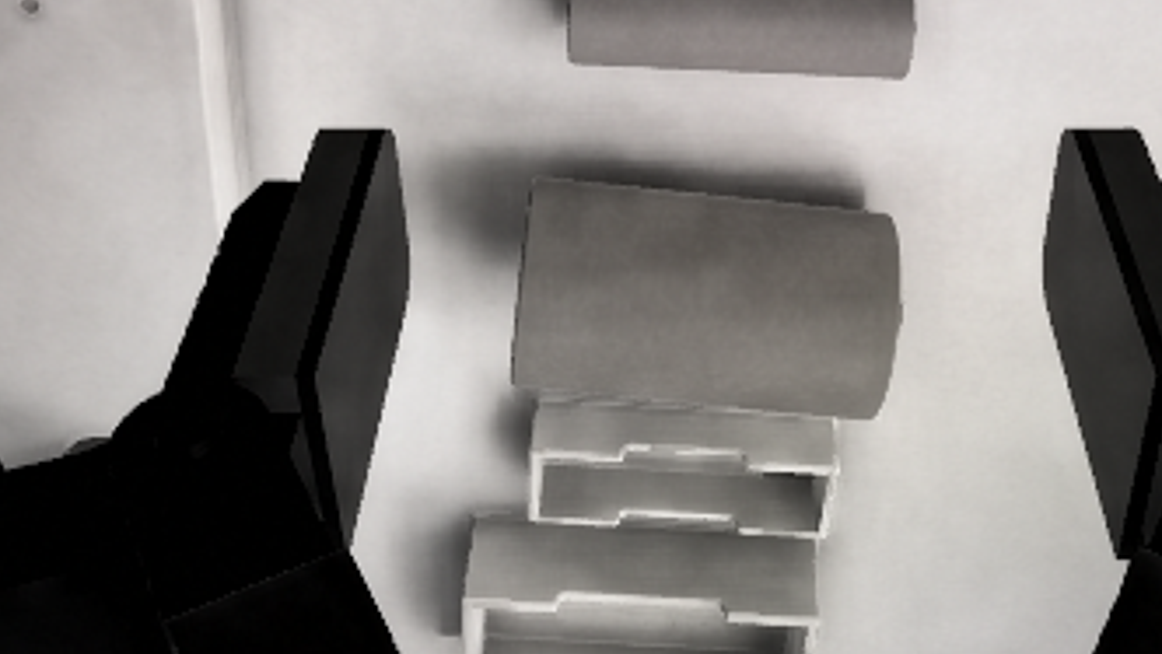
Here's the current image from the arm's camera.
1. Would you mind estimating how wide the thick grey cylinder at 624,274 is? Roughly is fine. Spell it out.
three centimetres
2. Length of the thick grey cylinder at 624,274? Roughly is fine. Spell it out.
six centimetres
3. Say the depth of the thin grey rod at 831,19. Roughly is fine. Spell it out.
twenty-three centimetres
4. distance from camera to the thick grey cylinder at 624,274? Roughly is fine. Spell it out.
twenty-four centimetres
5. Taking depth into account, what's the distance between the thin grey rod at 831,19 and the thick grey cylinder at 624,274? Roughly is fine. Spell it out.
five centimetres
